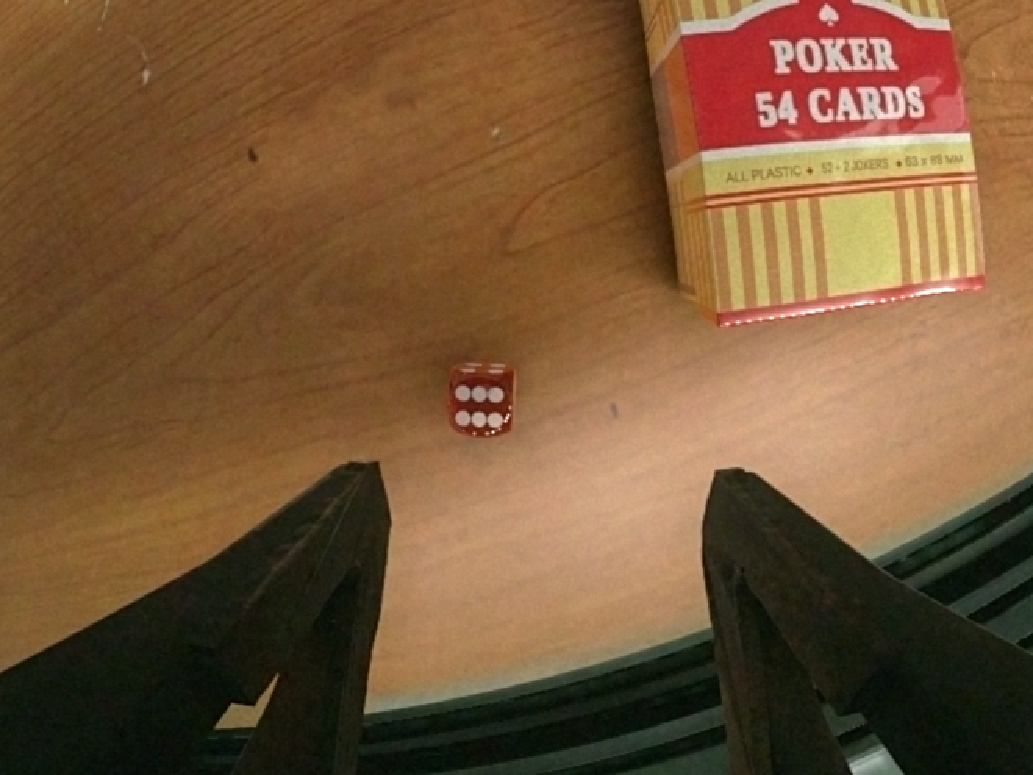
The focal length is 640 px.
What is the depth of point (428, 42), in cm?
15.8
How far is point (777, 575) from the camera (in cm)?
6.5
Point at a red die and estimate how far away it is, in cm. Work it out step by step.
Position in the image: (483, 403)
Edge pixels: (481, 362), (481, 437)
Apparent size = 437 - 362 = 75 px
Actual size ≈ 1.9 cm
Distance = focal length · actual size / apparent size = 640 · 1.9 / 75 = 16.2 cm
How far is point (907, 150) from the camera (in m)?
0.12
